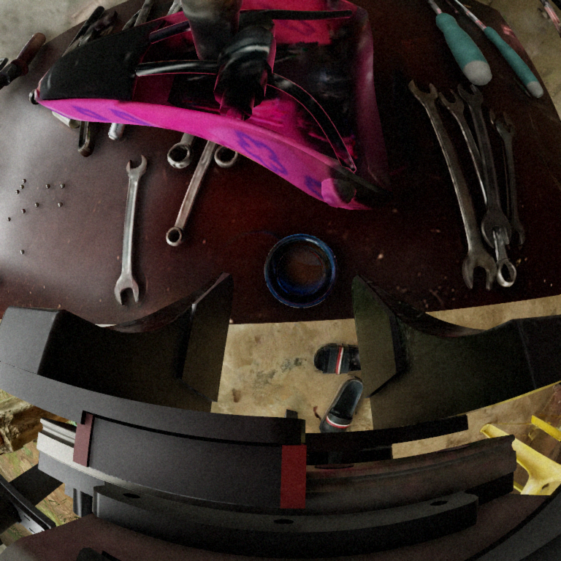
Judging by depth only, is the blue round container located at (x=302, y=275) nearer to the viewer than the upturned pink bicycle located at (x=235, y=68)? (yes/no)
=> No.
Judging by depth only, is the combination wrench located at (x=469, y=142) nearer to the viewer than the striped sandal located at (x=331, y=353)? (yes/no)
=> Yes.
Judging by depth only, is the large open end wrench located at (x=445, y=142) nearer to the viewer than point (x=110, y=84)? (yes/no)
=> No.
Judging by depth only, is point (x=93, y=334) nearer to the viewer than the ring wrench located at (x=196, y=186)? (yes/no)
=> Yes.
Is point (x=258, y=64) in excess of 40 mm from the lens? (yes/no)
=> Yes.
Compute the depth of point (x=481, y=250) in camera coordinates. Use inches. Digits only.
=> 6.4
